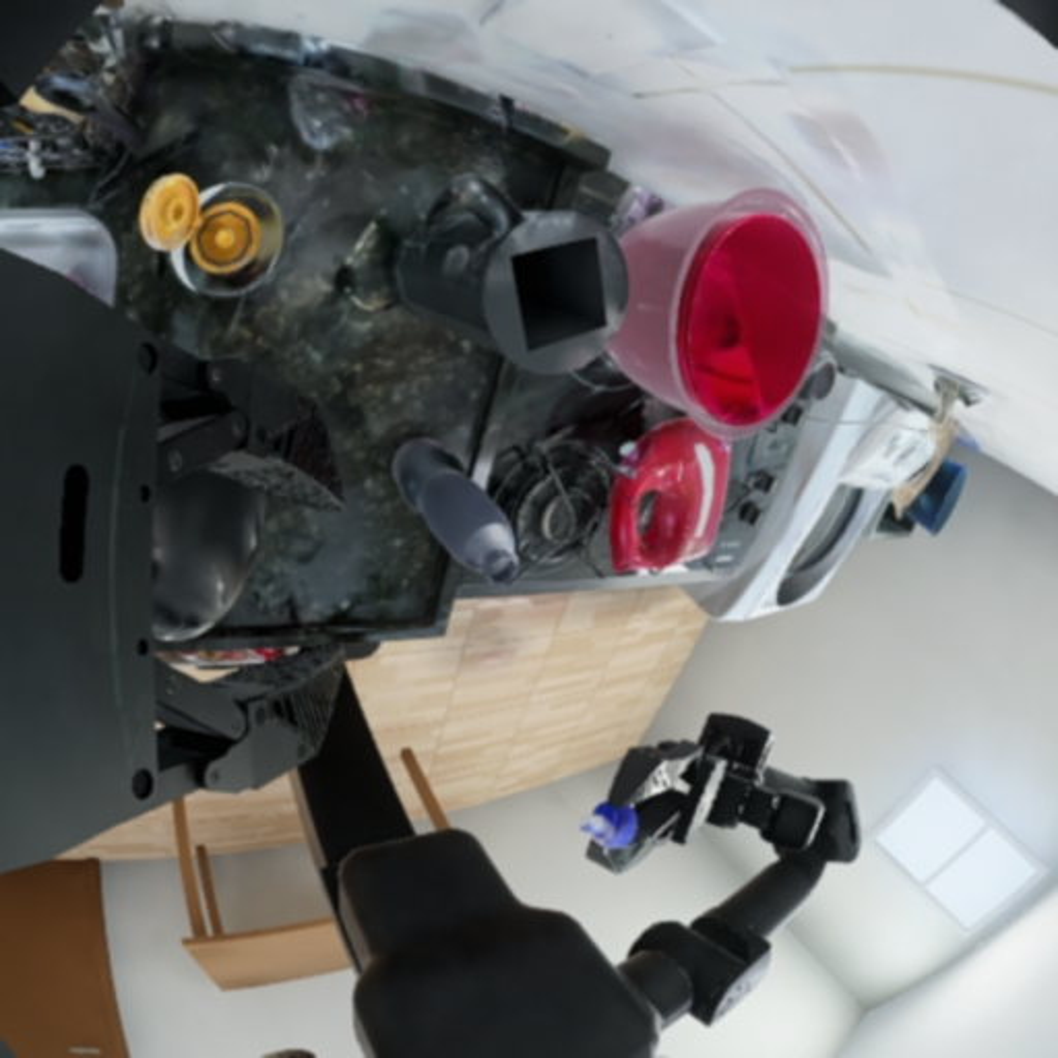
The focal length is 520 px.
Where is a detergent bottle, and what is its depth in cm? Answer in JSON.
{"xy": [480, 521], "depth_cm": 39.2}
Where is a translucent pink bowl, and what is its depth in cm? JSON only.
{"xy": [637, 335], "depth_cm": 38.0}
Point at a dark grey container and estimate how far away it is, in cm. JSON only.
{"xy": [563, 284], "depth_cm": 34.0}
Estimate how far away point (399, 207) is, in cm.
38.7
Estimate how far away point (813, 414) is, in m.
0.997
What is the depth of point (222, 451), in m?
0.108
